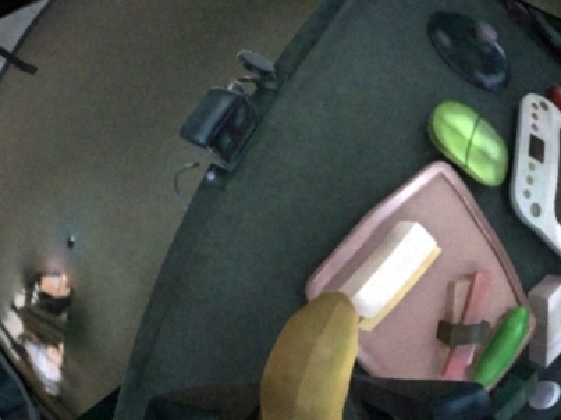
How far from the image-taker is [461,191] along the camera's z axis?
0.163 meters

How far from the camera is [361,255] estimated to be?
0.169 meters

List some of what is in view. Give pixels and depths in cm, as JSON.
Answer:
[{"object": "green toy vegetable", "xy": [473, 145], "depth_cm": 16.2}, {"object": "white kitchen appliance", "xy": [546, 205], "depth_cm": 13.9}, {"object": "white box", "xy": [551, 326], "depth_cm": 13.0}, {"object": "green cucumber", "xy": [503, 351], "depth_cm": 13.2}, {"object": "dark dome", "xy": [448, 28], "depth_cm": 17.9}, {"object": "white block", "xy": [380, 289], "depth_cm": 13.7}]

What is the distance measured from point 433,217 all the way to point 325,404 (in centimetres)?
15.0

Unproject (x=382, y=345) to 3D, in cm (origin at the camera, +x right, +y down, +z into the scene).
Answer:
(7.5, 10.3, 16.4)

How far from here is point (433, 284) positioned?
0.164 m

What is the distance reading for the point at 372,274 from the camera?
0.459 feet

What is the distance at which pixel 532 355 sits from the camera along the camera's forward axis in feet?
0.491

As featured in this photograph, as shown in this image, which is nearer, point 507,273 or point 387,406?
point 387,406

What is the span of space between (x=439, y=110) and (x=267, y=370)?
0.672ft

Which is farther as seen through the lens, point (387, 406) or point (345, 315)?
point (345, 315)

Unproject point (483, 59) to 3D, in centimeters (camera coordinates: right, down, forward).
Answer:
(20.6, -15.7, 17.2)

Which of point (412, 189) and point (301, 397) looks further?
point (412, 189)

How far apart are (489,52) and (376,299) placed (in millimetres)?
277

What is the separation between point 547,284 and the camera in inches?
5.91

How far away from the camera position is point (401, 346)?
0.163m

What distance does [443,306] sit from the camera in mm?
163
